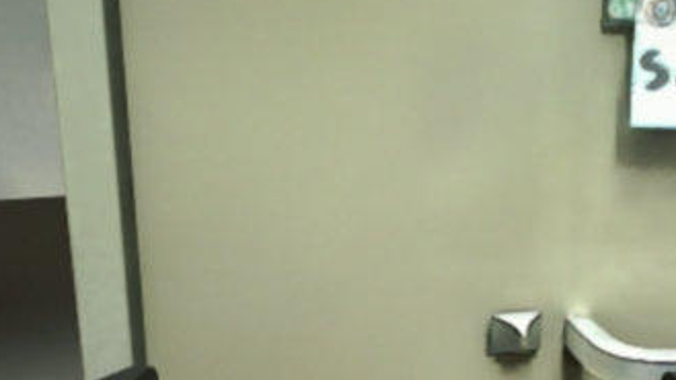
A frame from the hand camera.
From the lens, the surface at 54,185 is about 810 millimeters away.
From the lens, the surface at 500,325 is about 183 millimeters away.
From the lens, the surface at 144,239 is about 185 millimeters away.
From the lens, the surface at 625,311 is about 184 millimeters away.
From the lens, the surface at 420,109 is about 176 millimeters away.
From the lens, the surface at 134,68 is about 177 millimeters away.
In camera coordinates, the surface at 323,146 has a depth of 179 millimeters.
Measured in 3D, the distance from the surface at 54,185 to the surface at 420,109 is 732 millimeters.
